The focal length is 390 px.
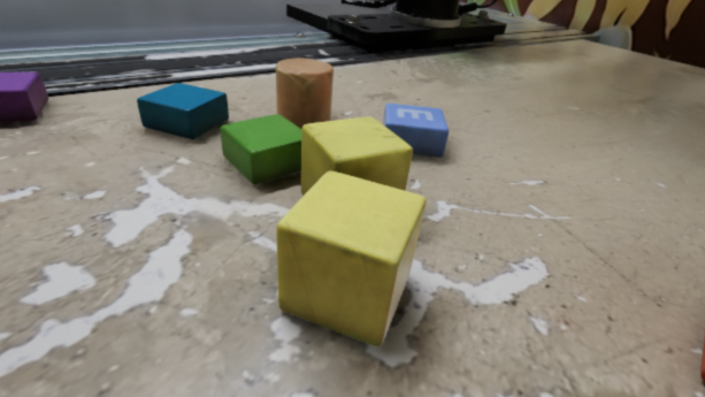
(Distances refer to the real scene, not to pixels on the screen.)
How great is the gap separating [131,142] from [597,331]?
0.194 m

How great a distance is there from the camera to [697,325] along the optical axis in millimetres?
117

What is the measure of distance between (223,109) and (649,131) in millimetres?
258

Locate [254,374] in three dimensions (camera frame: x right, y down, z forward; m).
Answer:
(-0.023, 0.041, 0.092)

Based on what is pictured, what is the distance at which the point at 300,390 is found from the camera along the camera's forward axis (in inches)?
3.54

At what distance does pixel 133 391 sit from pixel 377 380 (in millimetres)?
54

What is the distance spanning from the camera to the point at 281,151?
15.7 centimetres

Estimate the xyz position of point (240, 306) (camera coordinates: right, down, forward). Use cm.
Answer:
(-3.1, 3.0, 10.8)

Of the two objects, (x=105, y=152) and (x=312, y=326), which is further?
(x=105, y=152)

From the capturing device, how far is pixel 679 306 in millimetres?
122

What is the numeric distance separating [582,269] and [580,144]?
0.117m

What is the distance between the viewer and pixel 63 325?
99 millimetres

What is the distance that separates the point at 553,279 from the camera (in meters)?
0.128

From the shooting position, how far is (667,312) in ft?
0.393

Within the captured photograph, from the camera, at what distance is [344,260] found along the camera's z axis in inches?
3.48

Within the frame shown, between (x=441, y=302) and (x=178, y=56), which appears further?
(x=178, y=56)

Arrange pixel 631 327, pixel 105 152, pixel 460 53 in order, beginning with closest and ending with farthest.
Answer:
1. pixel 631 327
2. pixel 105 152
3. pixel 460 53
